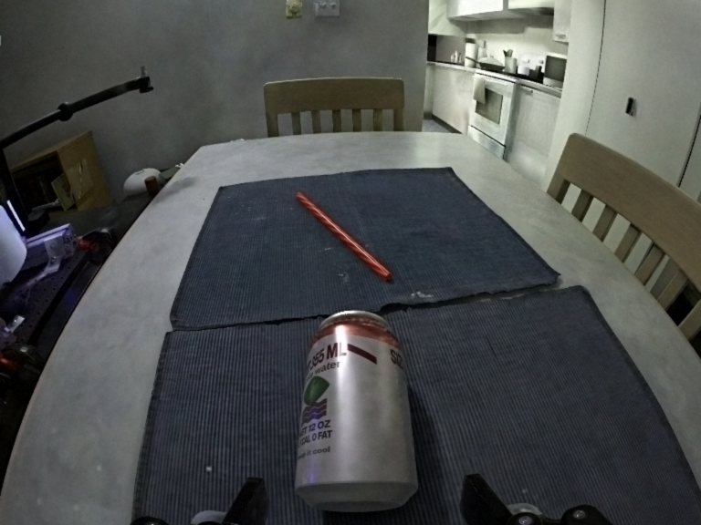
Input: to point at the spot at 476,365 how must the gripper move in left right and up down
Output: right 99 mm, then up 30 mm
Input: Estimate the straight-line distance from the gripper tips to the red straw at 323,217.
Output: 334 mm
Input: How far does the hand have to reach forward to get level with the blue cloth at 463,245?
Output: 236 mm
Input: Tell me the end-effector-frame translation to the spot at 216,221.
Output: left 198 mm, then up 193 mm, then forward 281 mm
Input: How much more forward travel do the fingers need to be level with the spot at 529,334?
Output: 134 mm
Input: how much further does the gripper need to advance to be level with the spot at 476,365
Output: 114 mm
Input: Is the blue cloth at 463,245 right of the gripper or left of it?
Output: right
Input: For the spot at 529,334, what's the left/right correction for the gripper?
Output: right 163 mm
